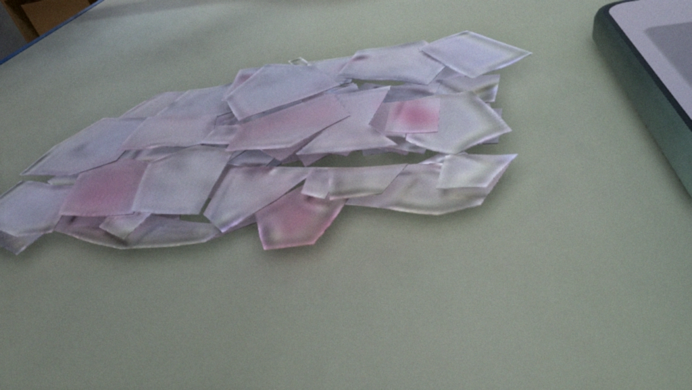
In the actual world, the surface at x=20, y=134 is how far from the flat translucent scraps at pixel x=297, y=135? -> Close to 136 mm.
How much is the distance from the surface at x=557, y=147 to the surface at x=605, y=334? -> That's roughly 51 mm.
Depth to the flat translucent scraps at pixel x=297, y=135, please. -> 115 mm, roughly.
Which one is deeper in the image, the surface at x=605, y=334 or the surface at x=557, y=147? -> I think the surface at x=557, y=147.
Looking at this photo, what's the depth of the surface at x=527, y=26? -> Estimated at 166 mm.
